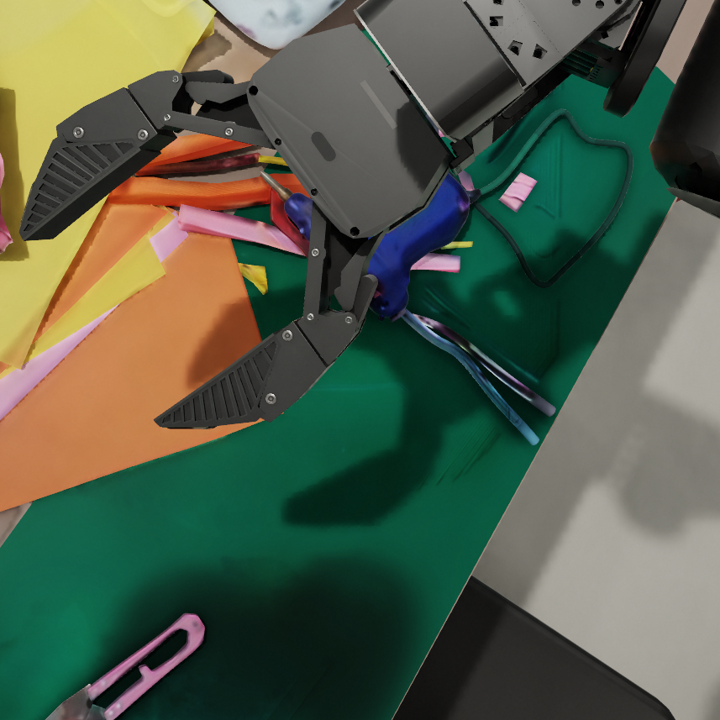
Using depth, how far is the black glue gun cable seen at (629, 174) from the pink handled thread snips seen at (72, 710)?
about 565 mm
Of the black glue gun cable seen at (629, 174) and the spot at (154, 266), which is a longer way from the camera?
the black glue gun cable seen at (629, 174)
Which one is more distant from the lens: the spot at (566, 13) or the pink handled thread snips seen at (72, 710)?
the pink handled thread snips seen at (72, 710)
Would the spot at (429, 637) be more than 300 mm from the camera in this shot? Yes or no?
yes
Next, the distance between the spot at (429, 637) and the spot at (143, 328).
about 296 mm
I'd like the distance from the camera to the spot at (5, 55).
about 677 mm
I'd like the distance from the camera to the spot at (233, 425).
about 703 mm
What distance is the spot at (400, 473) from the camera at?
about 734 mm
